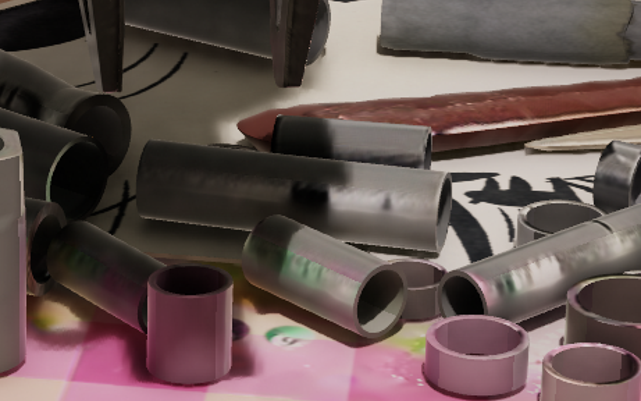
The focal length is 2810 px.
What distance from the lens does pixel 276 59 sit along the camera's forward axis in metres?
0.735

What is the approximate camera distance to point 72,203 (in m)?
0.849

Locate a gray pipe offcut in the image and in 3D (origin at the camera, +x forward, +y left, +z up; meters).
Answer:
(310, 263), at (0.775, 0.003, -0.017)

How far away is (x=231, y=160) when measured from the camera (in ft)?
2.728

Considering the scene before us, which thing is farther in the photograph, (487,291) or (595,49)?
(595,49)

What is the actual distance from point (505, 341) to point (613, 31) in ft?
0.787

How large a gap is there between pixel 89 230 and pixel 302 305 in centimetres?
6.4

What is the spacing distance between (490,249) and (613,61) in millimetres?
170

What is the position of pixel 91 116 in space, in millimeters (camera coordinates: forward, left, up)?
(885, 72, 26)

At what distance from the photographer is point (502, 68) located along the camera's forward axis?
0.981 m

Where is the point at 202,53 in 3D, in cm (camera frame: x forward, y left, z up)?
(98.7, 4.2, 5.2)

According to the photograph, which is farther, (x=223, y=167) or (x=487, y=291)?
(x=223, y=167)

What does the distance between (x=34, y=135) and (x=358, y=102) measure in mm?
122

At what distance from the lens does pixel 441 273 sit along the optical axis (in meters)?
0.795

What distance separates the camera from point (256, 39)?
97.1cm

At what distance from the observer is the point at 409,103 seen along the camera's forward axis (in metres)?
0.905

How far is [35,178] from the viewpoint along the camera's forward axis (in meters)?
0.828

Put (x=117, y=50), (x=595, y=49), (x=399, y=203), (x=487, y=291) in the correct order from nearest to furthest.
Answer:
(x=117, y=50) → (x=487, y=291) → (x=399, y=203) → (x=595, y=49)
